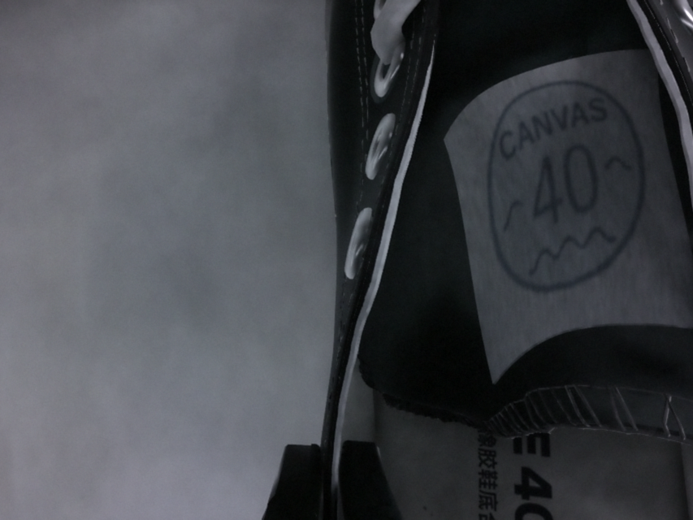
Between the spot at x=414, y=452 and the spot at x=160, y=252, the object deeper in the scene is the spot at x=160, y=252.
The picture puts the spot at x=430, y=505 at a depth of 13.6 cm.
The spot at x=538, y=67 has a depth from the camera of 8.0 cm.
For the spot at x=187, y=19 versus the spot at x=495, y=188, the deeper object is the spot at x=187, y=19.
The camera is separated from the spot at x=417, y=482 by 13.8 cm.
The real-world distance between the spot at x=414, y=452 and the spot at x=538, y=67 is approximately 9.2 cm.
